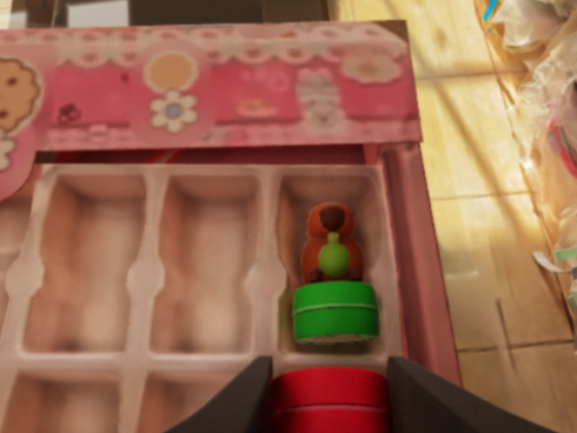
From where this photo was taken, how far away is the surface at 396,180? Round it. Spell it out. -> Thirteen centimetres.
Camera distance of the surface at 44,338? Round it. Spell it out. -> Thirteen centimetres.
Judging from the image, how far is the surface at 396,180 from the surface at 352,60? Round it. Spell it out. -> Four centimetres.
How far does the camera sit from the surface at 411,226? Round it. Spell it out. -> Thirteen centimetres.
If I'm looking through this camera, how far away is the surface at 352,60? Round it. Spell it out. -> Fourteen centimetres.
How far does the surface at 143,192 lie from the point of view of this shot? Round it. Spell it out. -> Fourteen centimetres.
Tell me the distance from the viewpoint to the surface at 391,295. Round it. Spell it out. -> Twelve centimetres.
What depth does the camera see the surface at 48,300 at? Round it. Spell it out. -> Thirteen centimetres.
